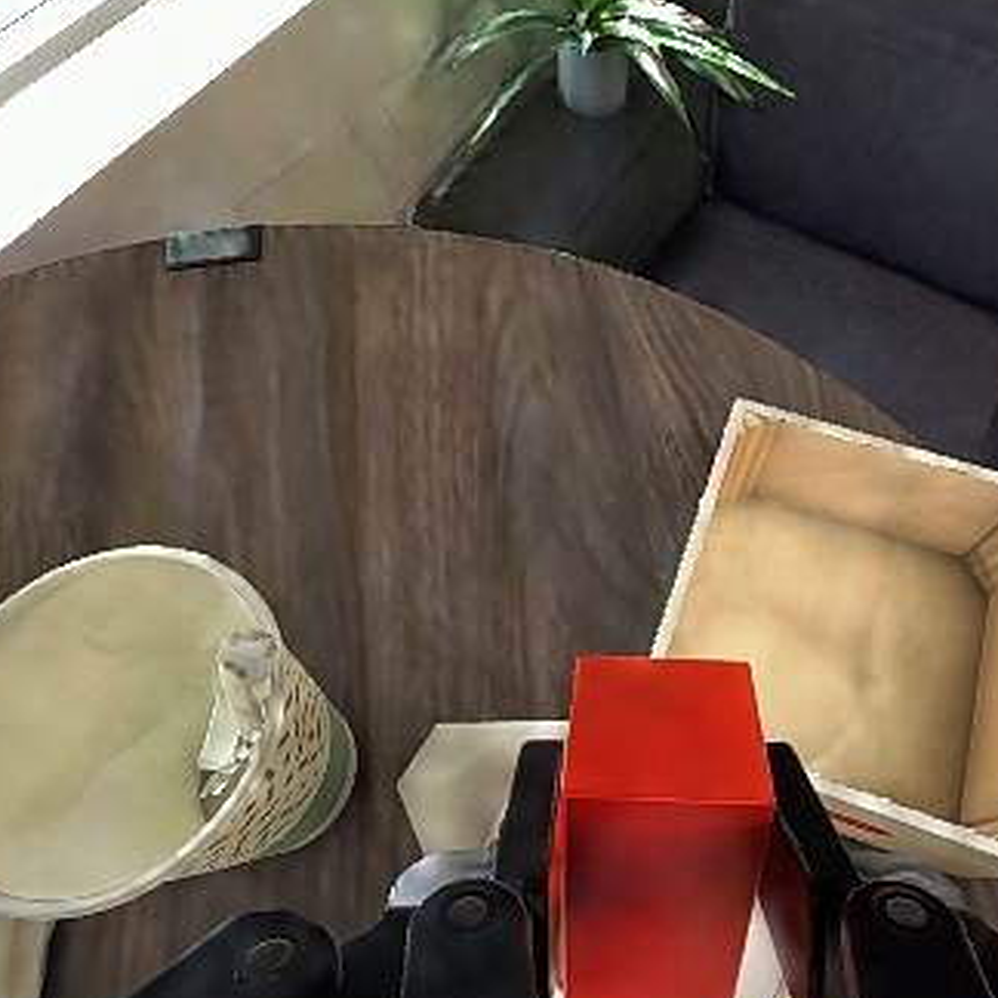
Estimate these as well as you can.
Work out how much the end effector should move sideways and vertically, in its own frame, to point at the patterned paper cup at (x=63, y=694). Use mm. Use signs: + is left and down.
(166, 23)
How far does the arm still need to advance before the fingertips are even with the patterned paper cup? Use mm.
90
